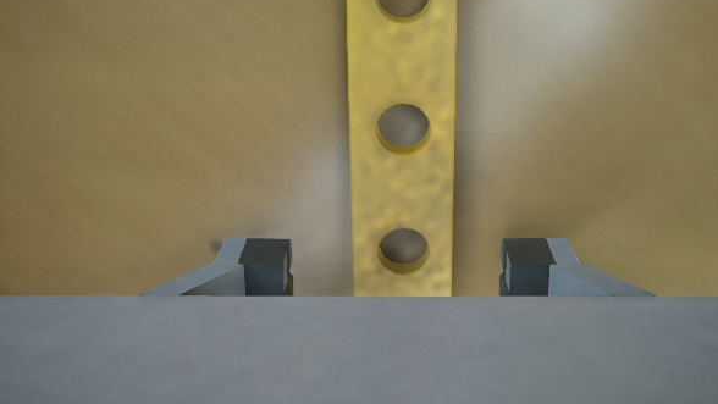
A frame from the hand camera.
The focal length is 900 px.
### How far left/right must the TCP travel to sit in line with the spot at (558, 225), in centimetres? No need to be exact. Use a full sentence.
To be in line with the spot at (558, 225), the fingertips should slide 4 cm right.

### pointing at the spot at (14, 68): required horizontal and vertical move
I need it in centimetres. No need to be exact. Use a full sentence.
Centering the claw on the spot at (14, 68) means moving it 9 cm left and 4 cm up.

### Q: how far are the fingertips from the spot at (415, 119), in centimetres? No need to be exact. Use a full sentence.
Distance from the claw tips to the spot at (415, 119) is estimated at 3 cm.

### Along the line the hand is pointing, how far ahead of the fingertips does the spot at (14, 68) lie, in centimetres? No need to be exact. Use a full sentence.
In the pointing direction, the distance still to close between the jaws and the spot at (14, 68) is 1 cm.

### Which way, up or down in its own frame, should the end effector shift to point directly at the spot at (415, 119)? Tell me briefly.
It's up in the gripper's frame.

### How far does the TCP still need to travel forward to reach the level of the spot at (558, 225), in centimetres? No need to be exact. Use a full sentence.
Only counting the approach direction, the spot at (558, 225) is forward of the fingertip plane by 1 cm.

